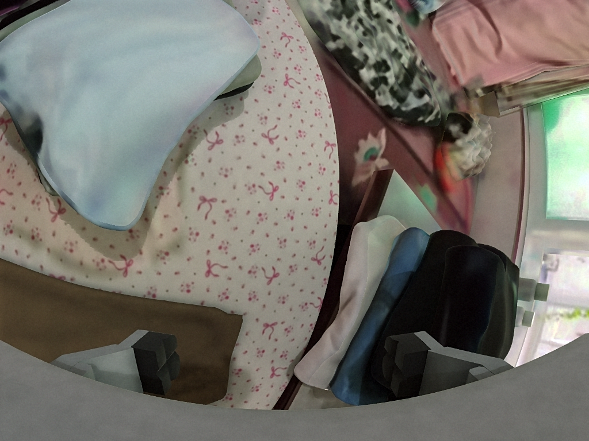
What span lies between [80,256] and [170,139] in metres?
0.173

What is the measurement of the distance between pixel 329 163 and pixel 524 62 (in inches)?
43.49

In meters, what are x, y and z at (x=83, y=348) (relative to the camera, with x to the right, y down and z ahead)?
(-0.251, 0.153, 0.231)

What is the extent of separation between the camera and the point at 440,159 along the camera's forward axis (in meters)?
0.748

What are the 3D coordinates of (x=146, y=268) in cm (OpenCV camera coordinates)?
(-17.4, 5.7, 28.6)

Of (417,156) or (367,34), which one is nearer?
(367,34)

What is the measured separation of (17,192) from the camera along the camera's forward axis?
0.194m

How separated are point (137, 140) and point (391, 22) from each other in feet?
2.380

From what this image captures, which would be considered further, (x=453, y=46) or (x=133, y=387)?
(x=453, y=46)

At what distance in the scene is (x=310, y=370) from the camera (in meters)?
0.347

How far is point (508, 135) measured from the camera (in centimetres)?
90.2

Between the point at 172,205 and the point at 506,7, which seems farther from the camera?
the point at 506,7

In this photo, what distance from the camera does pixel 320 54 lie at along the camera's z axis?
48.9cm

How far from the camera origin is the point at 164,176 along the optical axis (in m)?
0.295

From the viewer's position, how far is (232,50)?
24.7cm

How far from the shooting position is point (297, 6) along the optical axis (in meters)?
0.454

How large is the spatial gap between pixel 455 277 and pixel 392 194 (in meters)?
0.260
